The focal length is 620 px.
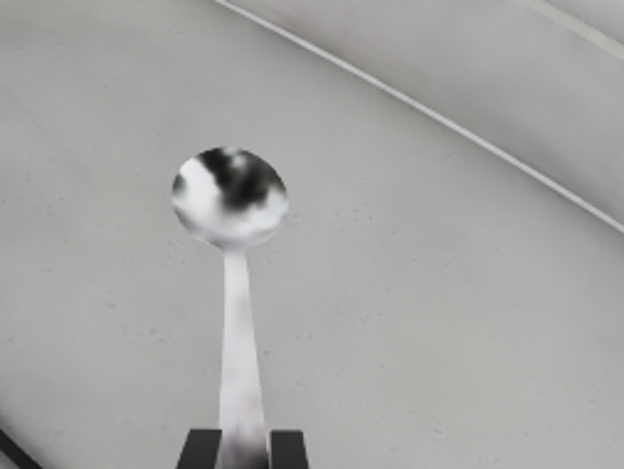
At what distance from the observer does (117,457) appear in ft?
0.739

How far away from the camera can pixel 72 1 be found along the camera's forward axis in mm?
419

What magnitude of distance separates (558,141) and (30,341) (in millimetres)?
319

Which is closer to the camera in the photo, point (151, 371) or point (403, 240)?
point (151, 371)

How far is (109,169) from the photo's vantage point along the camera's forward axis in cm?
32.0

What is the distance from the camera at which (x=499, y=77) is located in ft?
1.207

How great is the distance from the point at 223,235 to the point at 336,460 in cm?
11.8

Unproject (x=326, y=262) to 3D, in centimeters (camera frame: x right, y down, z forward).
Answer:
(0.7, 1.4, 31.1)

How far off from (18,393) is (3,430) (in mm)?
18

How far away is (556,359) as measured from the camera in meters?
0.300

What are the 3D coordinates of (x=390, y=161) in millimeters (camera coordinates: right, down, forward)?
(48, -43, 371)

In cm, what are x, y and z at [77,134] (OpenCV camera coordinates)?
(-13.2, -5.5, 33.2)

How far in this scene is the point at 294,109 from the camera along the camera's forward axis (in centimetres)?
38.4

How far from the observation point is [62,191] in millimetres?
303

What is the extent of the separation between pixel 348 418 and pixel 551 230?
0.183m

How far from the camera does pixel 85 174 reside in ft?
1.031

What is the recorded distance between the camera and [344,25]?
0.409 meters

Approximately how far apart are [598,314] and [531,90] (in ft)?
0.459

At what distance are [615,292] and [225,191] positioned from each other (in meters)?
0.255
